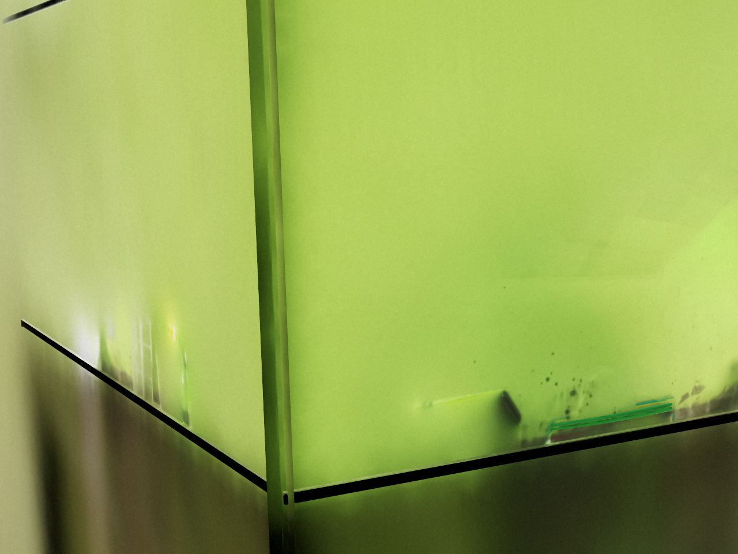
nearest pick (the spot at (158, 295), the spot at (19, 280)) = spot at (158, 295)
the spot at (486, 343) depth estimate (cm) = 170
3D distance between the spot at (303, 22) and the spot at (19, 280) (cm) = 170
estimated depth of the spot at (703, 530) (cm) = 192
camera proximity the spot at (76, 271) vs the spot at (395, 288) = spot at (395, 288)
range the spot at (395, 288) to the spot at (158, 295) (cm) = 53
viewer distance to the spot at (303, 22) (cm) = 153
